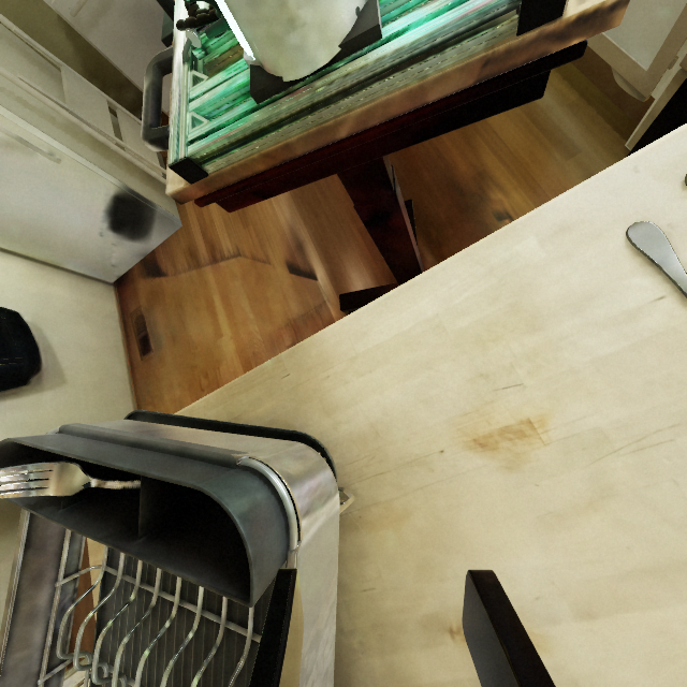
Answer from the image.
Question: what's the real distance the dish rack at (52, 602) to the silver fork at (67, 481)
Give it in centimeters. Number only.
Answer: 20.9

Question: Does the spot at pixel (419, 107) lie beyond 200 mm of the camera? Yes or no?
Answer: yes

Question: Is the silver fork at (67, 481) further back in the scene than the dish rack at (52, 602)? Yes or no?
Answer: no

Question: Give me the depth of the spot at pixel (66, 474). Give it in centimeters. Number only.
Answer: 23.0

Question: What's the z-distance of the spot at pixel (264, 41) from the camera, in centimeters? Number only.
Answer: 31.7

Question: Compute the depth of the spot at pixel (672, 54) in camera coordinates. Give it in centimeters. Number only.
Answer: 75.2

